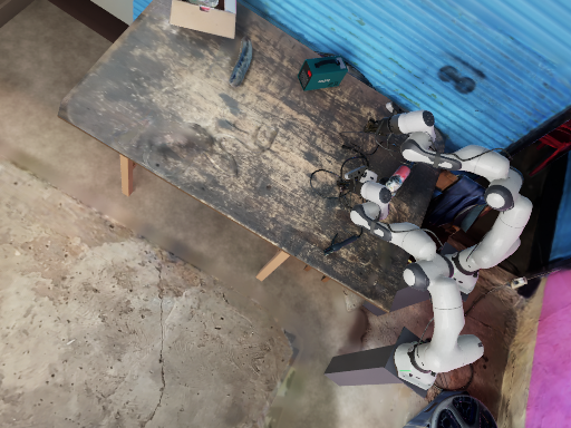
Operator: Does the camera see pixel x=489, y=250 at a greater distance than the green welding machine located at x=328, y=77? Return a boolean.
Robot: False
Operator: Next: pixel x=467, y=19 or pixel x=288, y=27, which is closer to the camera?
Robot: pixel x=467, y=19
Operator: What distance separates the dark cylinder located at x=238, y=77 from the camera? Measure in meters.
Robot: 2.32
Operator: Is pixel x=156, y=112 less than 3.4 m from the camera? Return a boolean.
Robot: True
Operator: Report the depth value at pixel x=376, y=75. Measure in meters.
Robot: 2.66
